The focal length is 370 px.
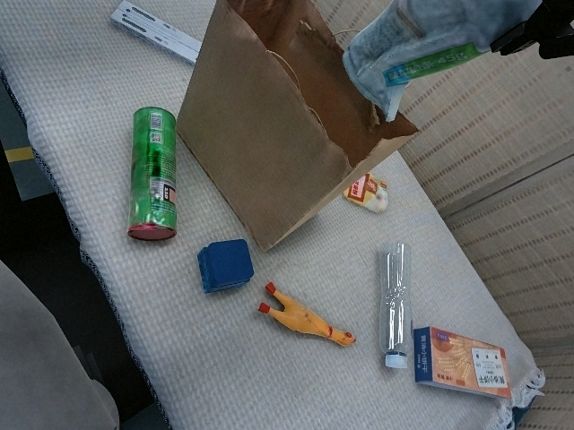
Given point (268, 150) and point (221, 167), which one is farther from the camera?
point (221, 167)

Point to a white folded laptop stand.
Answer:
(142, 19)

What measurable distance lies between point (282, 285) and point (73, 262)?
697mm

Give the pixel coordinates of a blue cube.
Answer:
[223, 260]

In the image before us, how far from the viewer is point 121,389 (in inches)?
37.55

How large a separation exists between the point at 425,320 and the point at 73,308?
87.9 centimetres

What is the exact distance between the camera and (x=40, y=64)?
1.967 ft

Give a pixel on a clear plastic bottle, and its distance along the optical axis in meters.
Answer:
[393, 341], 0.633 meters

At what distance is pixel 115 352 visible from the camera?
97.9 cm

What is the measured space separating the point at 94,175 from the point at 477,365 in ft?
2.487

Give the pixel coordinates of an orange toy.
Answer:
(289, 318)

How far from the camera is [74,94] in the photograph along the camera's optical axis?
605 millimetres

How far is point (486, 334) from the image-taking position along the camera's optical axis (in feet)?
2.655

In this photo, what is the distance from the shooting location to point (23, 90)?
57.0 cm

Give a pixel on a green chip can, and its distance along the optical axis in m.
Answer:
(152, 193), 0.527 m

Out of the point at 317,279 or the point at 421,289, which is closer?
the point at 317,279

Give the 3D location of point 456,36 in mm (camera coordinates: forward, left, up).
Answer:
(288, -133, 140)

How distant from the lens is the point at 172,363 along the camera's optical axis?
0.513 m

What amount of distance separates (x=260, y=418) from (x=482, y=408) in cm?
47.1

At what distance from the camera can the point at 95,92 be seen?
623 mm

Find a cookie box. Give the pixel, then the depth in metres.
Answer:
(482, 370), 0.704 metres

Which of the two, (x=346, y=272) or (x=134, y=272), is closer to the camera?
(x=134, y=272)

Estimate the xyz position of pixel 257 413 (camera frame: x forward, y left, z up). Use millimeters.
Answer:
(537, 42, -289)
